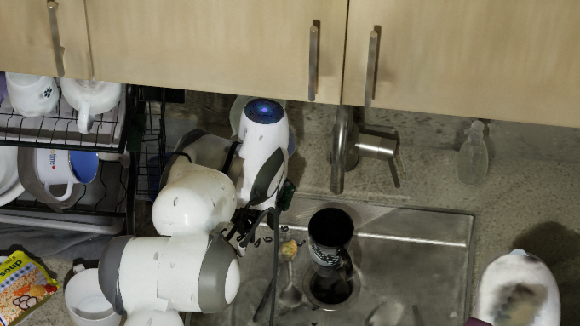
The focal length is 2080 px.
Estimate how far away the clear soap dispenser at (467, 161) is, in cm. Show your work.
Real size ≈ 5.9 cm
Edges: (456, 160), (487, 163)
Size in the image = √((487 - 456)² + (163 - 160)²) = 31 px
Depth = focal length × real size / size in the image = 2080 × 5.9 / 31 = 395.9 cm
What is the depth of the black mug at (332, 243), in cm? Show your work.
Real size ≈ 8.1 cm
Edges: (308, 243), (350, 244)
Size in the image = √((350 - 308)² + (244 - 243)²) = 42 px
Depth = focal length × real size / size in the image = 2080 × 8.1 / 42 = 401.1 cm
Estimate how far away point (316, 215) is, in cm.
393.0
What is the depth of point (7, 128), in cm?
370.9
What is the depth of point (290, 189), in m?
3.725
